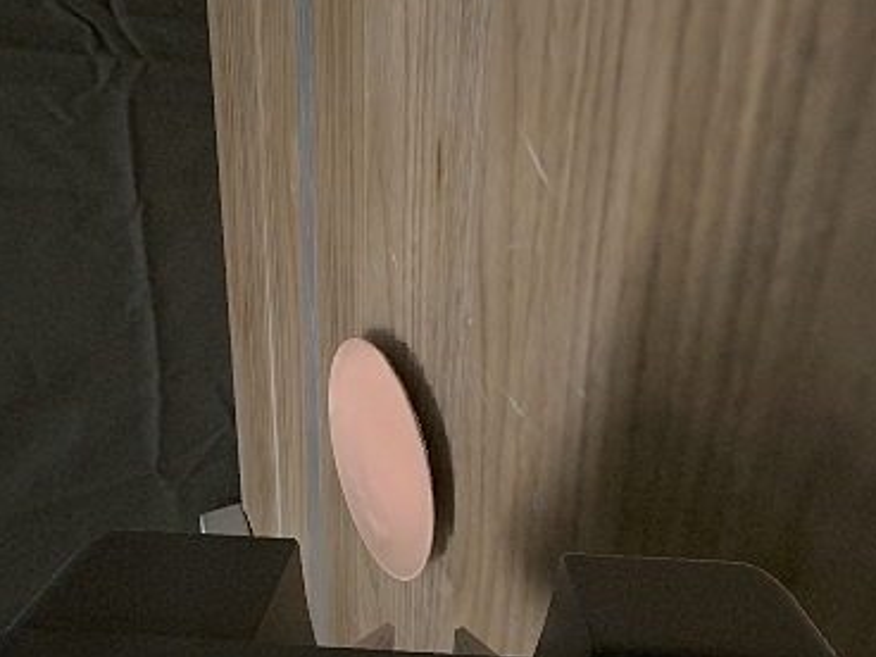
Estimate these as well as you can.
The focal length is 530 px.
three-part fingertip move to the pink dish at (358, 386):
Left by 35 millimetres, up by 17 millimetres and forward by 113 millimetres
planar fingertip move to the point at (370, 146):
Left by 26 millimetres and up by 125 millimetres
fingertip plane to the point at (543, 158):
29 millimetres
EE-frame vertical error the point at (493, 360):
Up by 64 millimetres
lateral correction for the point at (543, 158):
Right by 30 millimetres
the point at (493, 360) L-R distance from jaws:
Right by 20 millimetres
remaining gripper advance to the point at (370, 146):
116 millimetres
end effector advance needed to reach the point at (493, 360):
39 millimetres
